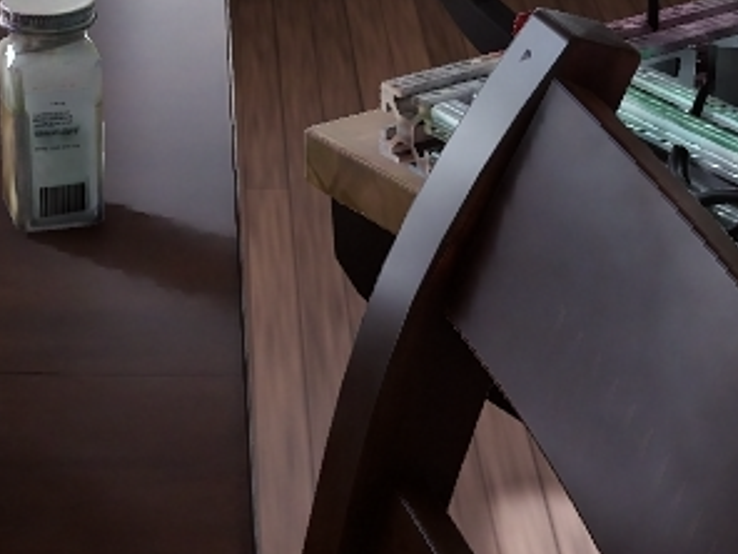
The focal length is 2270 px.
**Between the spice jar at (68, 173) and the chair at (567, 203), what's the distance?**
~40.6 cm

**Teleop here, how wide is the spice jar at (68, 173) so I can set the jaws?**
~4.9 cm

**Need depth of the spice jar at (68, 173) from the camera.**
~102.5 cm

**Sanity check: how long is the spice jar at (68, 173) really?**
~9.0 cm

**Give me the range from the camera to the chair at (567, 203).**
~64.7 cm

